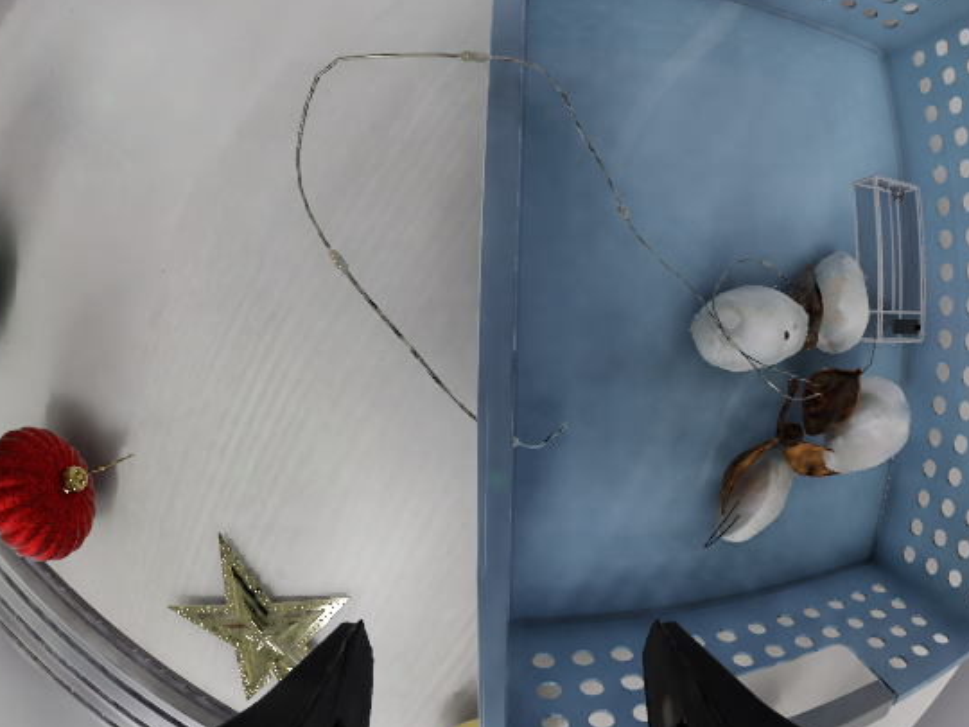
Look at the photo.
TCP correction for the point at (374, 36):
Left: 5.2 centimeters, then up: 14.8 centimeters
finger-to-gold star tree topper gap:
14.0 centimeters
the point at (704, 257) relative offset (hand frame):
Right: 7.1 centimeters, then up: 6.4 centimeters, then forward: 10.5 centimeters
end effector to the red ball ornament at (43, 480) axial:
3.2 centimeters
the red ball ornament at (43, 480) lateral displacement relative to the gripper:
Left: 17.7 centimeters
